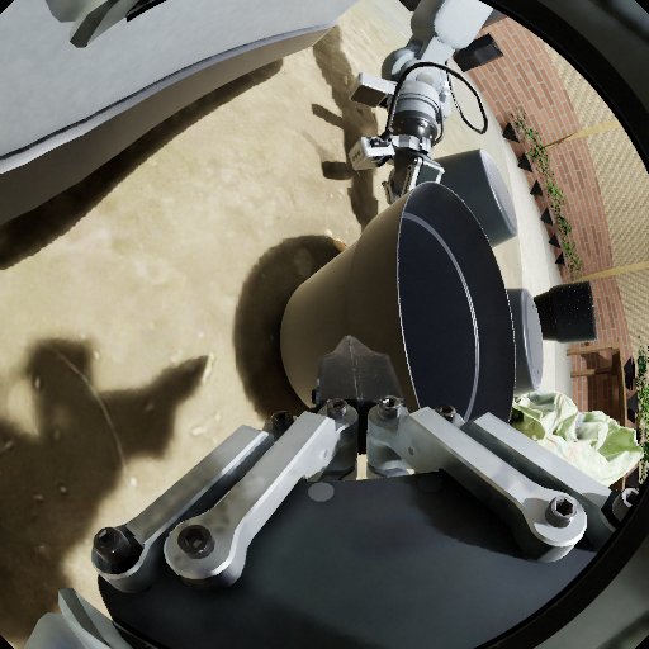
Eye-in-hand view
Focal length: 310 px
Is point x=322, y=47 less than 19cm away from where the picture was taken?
no
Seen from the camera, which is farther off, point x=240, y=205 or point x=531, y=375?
point x=531, y=375
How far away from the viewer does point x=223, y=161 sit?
26.8cm
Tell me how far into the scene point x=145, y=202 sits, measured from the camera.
21.3cm
